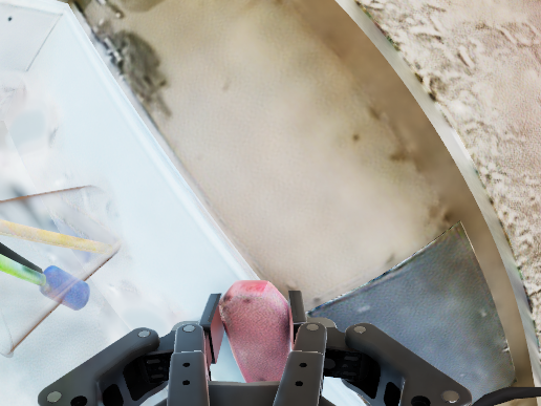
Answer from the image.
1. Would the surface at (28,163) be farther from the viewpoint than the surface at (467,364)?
yes
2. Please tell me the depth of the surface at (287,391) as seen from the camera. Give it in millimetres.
72mm
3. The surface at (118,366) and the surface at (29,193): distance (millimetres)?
172mm
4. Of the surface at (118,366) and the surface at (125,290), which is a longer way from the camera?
the surface at (125,290)
